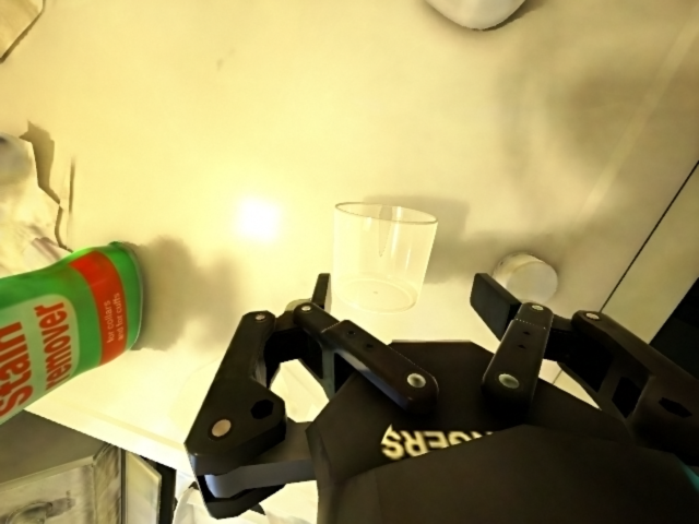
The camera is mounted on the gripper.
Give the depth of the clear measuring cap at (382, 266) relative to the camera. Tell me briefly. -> It's about 151 millimetres away.
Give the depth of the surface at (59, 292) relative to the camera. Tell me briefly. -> It's about 194 millimetres away.
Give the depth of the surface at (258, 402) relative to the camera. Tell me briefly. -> It's about 72 millimetres away.
